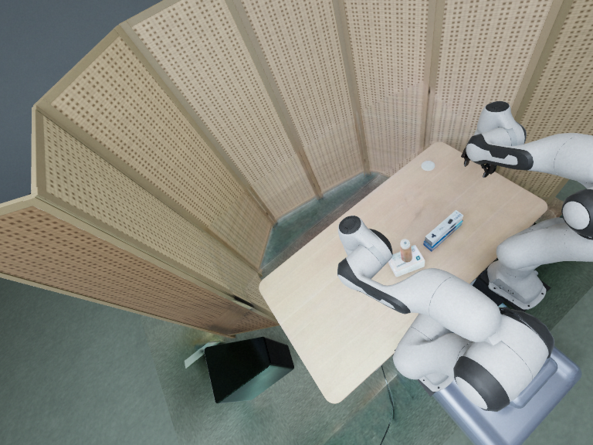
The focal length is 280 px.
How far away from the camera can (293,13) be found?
141.5 centimetres

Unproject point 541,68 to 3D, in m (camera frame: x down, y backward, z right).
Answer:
(-0.721, -1.167, 1.146)

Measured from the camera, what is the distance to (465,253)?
123.0 centimetres

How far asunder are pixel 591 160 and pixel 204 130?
1.70 m

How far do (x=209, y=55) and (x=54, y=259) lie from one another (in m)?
1.11

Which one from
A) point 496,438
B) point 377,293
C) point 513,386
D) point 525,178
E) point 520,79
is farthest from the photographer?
point 525,178

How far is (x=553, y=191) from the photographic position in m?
1.77

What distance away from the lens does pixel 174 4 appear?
125.5 cm

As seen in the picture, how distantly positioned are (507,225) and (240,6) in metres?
1.64

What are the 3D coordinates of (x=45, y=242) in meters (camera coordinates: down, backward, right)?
(0.060, -0.899, -0.725)

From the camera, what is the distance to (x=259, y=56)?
152.6 cm

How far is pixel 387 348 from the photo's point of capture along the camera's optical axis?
1.15m

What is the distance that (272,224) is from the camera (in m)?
2.52

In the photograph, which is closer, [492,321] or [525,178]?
[492,321]

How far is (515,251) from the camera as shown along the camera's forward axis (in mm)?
812

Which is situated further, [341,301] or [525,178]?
[525,178]

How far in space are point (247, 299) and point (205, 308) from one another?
22.4 centimetres
